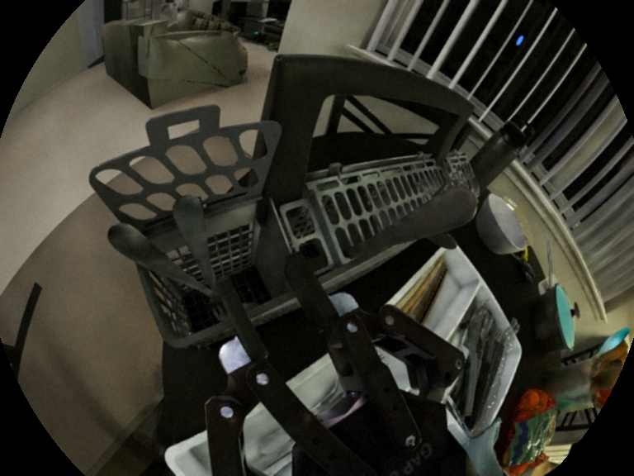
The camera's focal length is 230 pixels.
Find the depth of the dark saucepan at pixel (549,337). Roughly 32.3 cm.
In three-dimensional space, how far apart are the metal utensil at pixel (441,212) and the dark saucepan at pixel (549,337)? Roughly 62.4 cm.
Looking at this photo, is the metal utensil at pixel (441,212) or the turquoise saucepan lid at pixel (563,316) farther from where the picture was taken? The turquoise saucepan lid.
